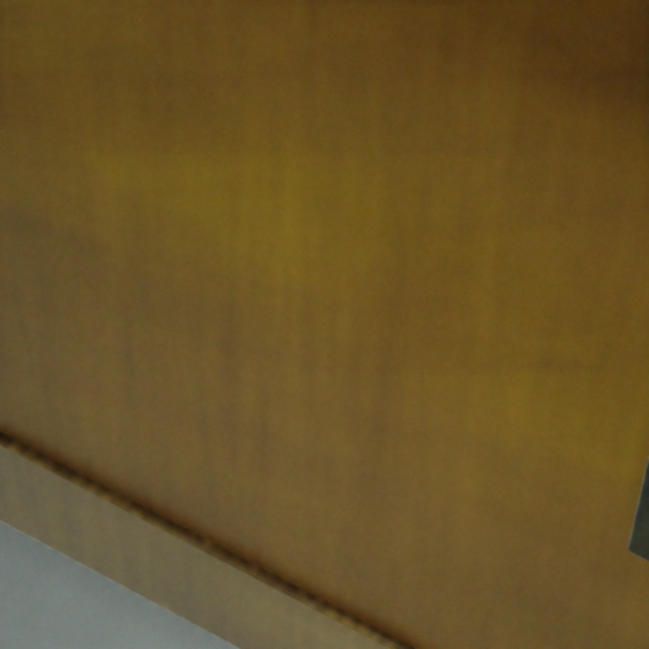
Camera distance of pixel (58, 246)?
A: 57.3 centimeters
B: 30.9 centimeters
A: 57.3 centimeters
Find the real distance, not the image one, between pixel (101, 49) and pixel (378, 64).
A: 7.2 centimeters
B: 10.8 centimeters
A: 7.2 centimeters
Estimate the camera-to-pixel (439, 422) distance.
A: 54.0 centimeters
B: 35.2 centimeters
A: 54.0 centimeters
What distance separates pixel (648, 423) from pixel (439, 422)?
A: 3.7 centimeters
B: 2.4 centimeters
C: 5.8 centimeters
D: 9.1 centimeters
C: 5.8 centimeters
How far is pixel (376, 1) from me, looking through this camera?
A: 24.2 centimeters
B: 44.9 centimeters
B: 44.9 centimeters
